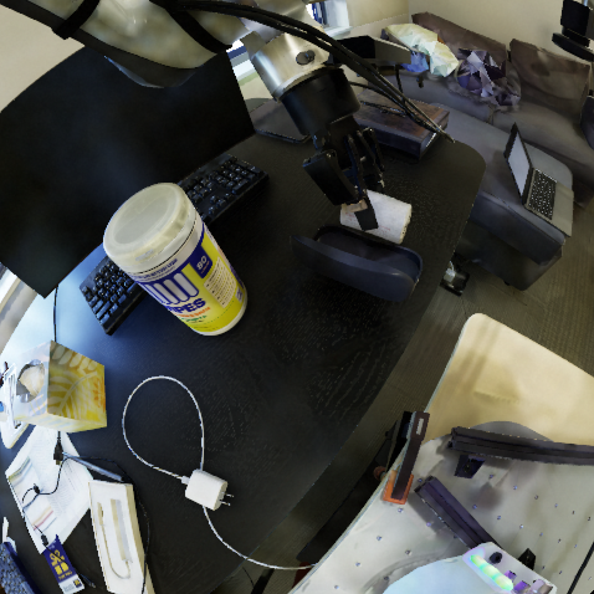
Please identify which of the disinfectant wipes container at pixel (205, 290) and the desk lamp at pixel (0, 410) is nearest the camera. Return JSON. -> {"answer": "disinfectant wipes container"}
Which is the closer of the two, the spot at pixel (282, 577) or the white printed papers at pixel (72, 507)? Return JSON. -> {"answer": "white printed papers at pixel (72, 507)"}
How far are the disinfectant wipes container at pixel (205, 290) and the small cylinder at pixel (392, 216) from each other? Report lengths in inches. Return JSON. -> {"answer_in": 8.9}
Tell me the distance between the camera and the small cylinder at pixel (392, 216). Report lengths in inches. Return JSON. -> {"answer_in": 11.5}
